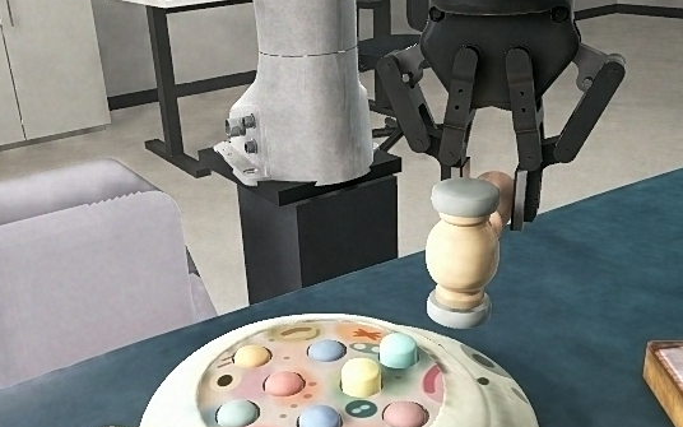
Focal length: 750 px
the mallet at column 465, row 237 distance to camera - 15 inches
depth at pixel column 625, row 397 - 19 inches
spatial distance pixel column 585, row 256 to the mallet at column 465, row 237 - 13 inches
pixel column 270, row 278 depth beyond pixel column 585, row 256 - 10 inches
